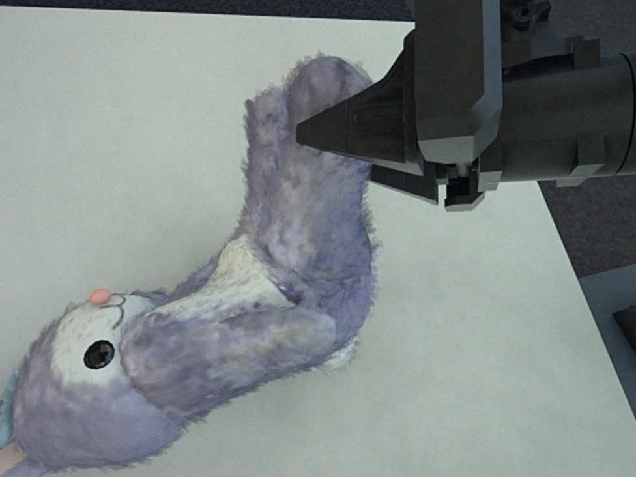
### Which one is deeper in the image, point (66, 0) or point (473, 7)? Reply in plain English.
Checking point (473, 7) against point (66, 0), the farther from the camera turns out to be point (66, 0).

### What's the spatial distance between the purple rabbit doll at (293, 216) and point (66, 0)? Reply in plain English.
As the crow flies, the purple rabbit doll at (293, 216) to point (66, 0) is 189.0 cm.

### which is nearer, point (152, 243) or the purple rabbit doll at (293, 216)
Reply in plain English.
Of point (152, 243) and the purple rabbit doll at (293, 216), nearest the camera position is the purple rabbit doll at (293, 216).

